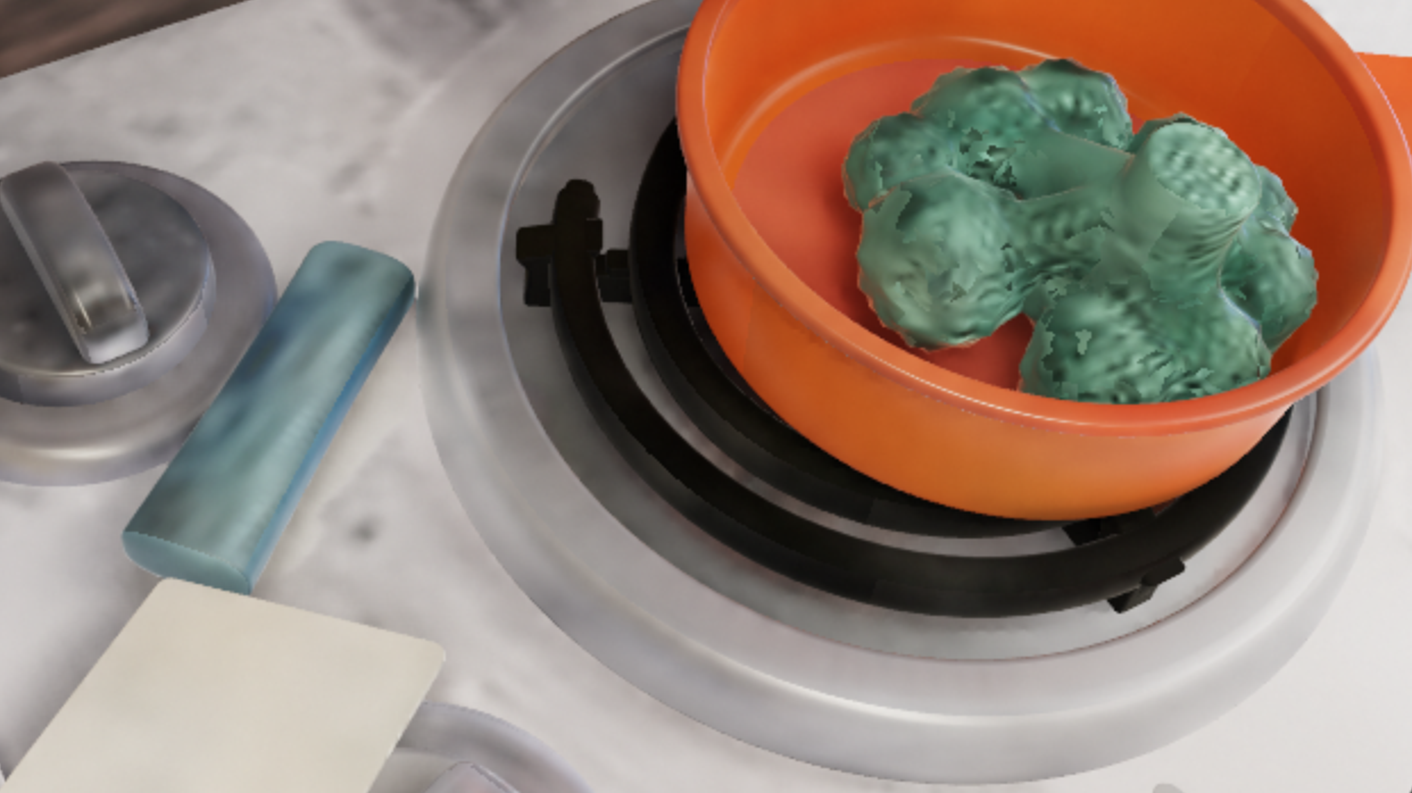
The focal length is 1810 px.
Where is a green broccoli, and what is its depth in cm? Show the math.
Pixel: (1103, 251)
Edge pixels: (850, 143), (1296, 329)
Apparent span = sqrt((1296 - 850)^2 + (329 - 143)^2) = 483 px
Real span ≈ 5.8 cm
Distance = focal length * real span / apparent span = 1810 * 5.8 / 483 = 21.7 cm
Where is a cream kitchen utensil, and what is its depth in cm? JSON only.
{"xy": [221, 673], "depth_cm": 20.9}
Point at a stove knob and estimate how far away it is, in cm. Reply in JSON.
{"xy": [42, 264], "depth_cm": 23.4}
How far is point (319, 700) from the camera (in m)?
0.207
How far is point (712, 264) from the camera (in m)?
0.222
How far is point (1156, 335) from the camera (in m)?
0.210
